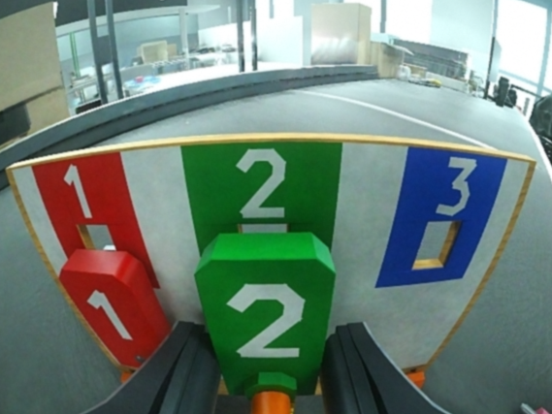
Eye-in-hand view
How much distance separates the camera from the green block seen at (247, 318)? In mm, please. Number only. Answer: 67
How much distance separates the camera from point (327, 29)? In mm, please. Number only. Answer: 1351
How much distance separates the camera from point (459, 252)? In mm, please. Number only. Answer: 85
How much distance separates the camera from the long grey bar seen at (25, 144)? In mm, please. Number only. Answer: 421
